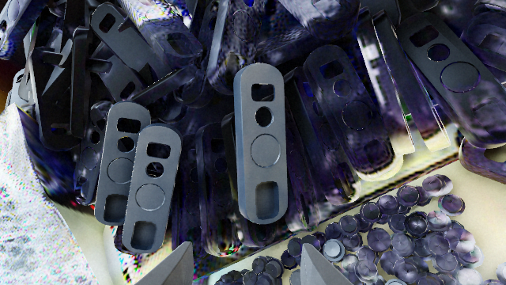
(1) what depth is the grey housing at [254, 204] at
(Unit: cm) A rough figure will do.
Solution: Looks like 17 centimeters.
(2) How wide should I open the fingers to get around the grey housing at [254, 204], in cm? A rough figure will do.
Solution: roughly 3 centimeters
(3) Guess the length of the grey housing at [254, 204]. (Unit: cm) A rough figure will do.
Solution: Somewhere around 9 centimeters.
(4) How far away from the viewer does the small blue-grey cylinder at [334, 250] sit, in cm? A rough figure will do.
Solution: Roughly 18 centimeters from the viewpoint.
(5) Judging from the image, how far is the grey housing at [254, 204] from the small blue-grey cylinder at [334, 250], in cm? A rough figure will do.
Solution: The distance is about 6 centimeters.
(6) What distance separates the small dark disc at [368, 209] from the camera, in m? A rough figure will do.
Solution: That's 0.18 meters.
